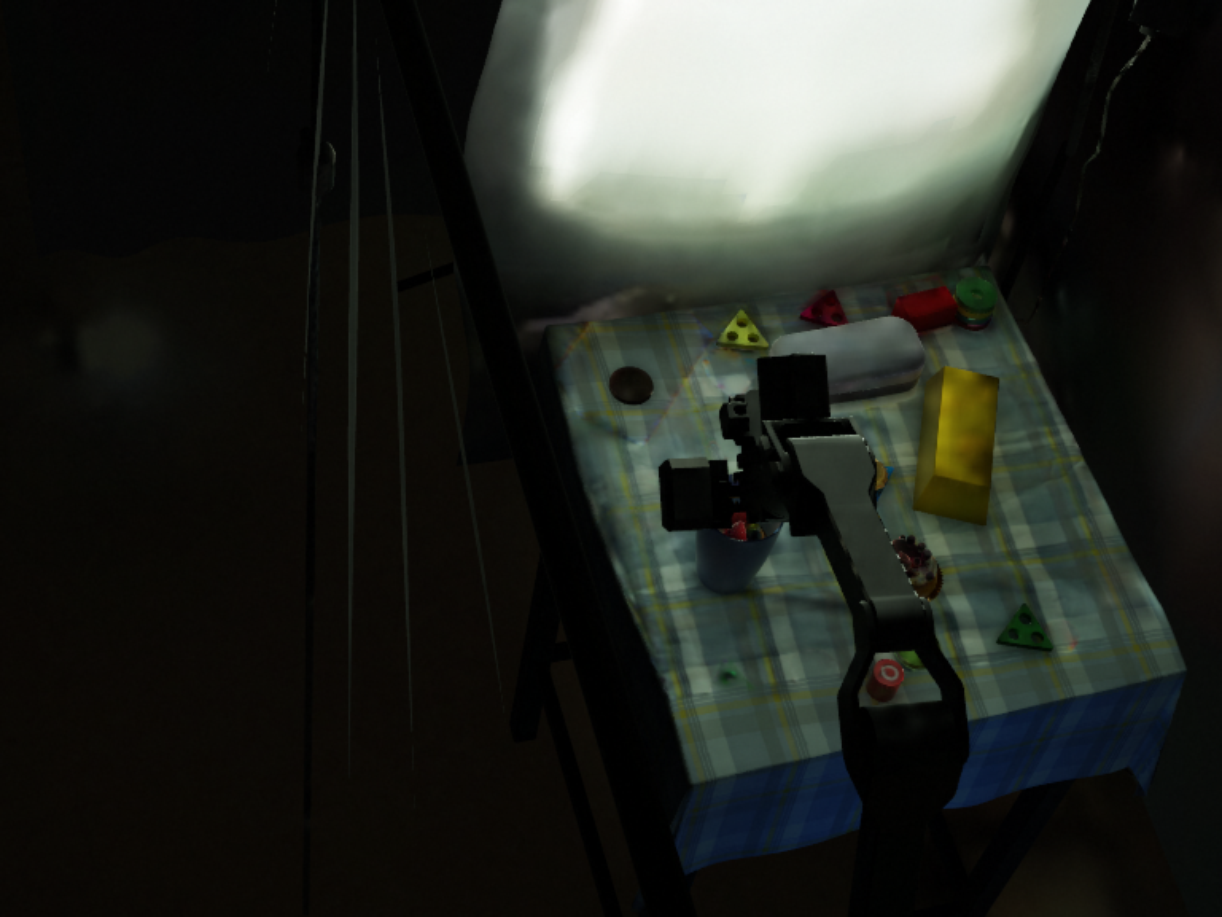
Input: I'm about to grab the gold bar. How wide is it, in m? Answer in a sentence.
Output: In reality, the gold bar is 0.08 m wide.
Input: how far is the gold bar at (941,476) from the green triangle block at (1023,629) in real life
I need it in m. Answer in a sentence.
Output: The distance separating the green triangle block at (1023,629) and the gold bar at (941,476) is roughly 0.17 m.
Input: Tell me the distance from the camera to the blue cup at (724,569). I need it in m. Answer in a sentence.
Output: From the lens, the blue cup at (724,569) is about 1.88 m away.
